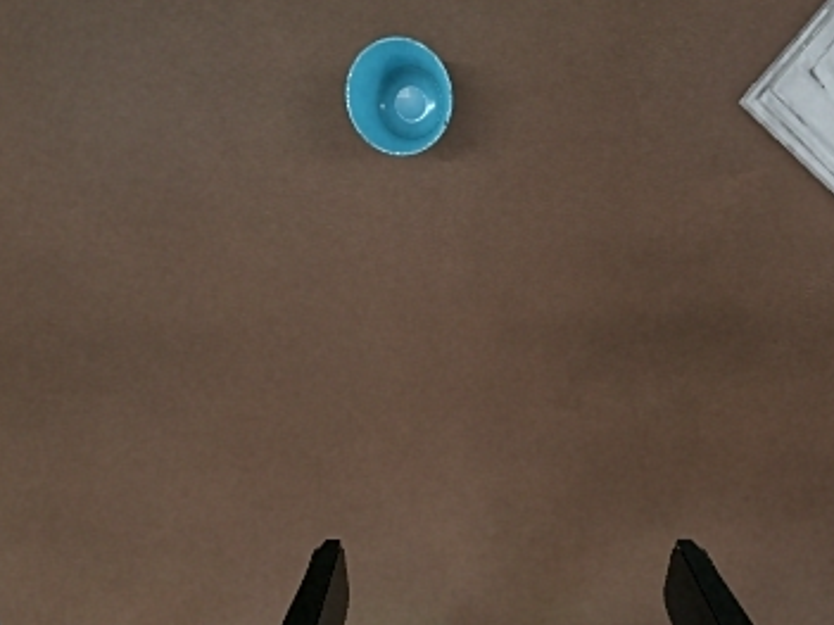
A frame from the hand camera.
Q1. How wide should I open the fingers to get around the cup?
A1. Probably around 8.0 cm.

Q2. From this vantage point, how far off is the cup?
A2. Looks like 42.6 cm.

